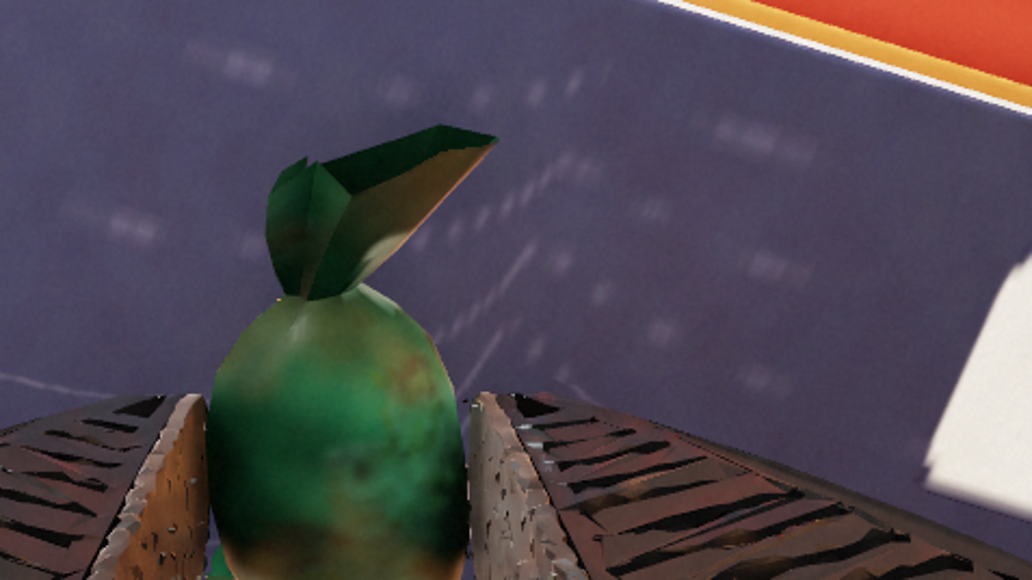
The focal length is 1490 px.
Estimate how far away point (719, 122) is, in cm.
14.5
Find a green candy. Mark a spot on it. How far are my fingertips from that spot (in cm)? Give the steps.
Where the fingertips would meet: at (338, 451), depth ≈ 10.2 cm
Green candy: at (308, 410), depth ≈ 9.4 cm
Forward = object depth - fingertip depth = 9.4 - 10.2 = -0.8 cm
Right of the fingertips ≈ -0.2 cm
Down from the fingertips ≈ -0.5 cm
Total distance = √(forward² + right² + down²) = √((-0.8)² + (-0.2)² + (-0.5)²) = 1.0 cm
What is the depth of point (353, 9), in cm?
14.5
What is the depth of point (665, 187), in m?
0.147
